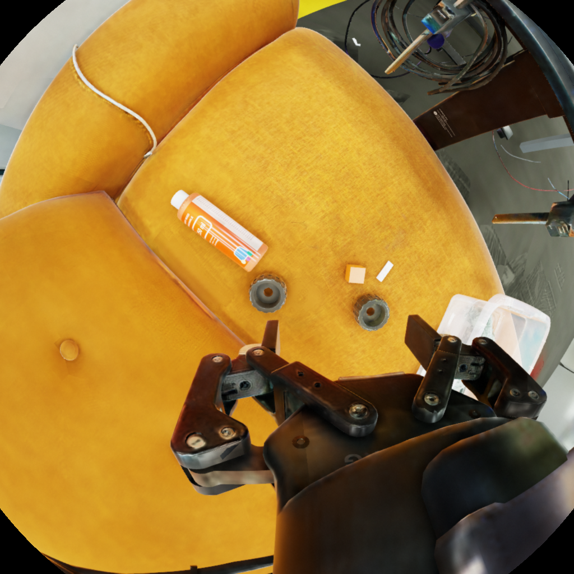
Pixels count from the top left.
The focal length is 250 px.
[INFO] camera range gap pixel <285, 32> over the white cable located at <121, 106>: 7.9 centimetres
[INFO] camera range gap the toy wheel located at <259, 283> over pixel <56, 429>: 24.1 centimetres
[INFO] camera range gap pixel <357, 29> over the coiled cable located at <444, 87>: 40.5 centimetres
[INFO] camera range gap pixel <126, 211> over pixel <239, 520>: 16.4 centimetres
[INFO] camera range to the orange bottle located at <236, 240>: 34.1 centimetres
[INFO] real distance the orange bottle located at <236, 240> to the white cable located at <121, 106>: 26.9 centimetres
[INFO] line length pixel <285, 32> to the toy wheel located at <259, 283>: 49.9 centimetres
